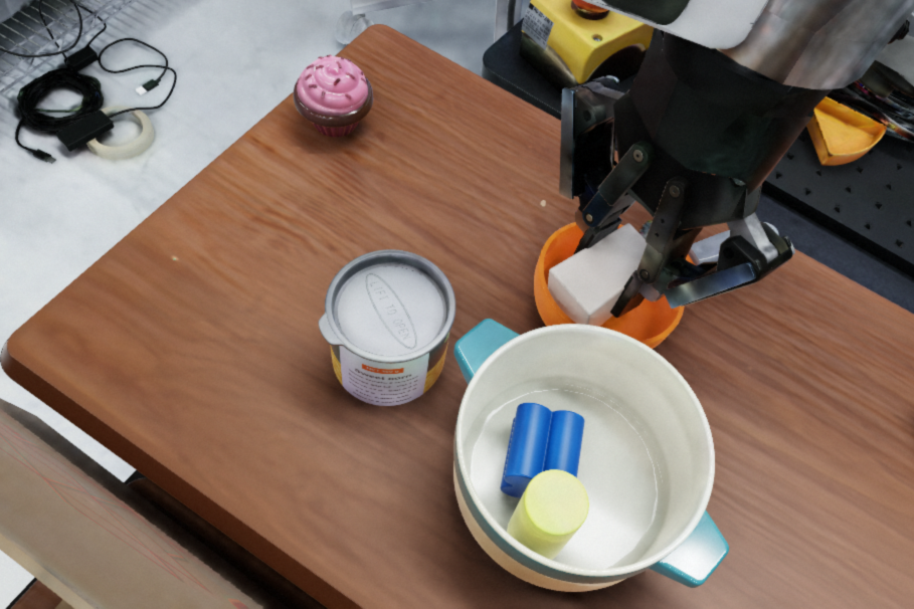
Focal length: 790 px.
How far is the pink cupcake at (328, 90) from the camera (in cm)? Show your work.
Real size ≈ 4.6 cm
Opposite edges: (305, 68), (360, 119)
Size in pixels = sqrt((360 - 305)^2 + (119 - 68)^2) = 75 px
Depth = focal length * real size / size in pixels = 790 * 4.6 / 75 = 48.5 cm
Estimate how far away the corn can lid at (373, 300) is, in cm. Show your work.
Real size ≈ 6.6 cm
Opposite edges: (328, 285), (451, 326)
Size in pixels = sqrt((451 - 328)^2 + (326 - 285)^2) = 130 px
Depth = focal length * real size / size in pixels = 790 * 6.6 / 130 = 40.1 cm
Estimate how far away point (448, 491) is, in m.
0.416
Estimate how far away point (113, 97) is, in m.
1.480
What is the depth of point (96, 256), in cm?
130.3
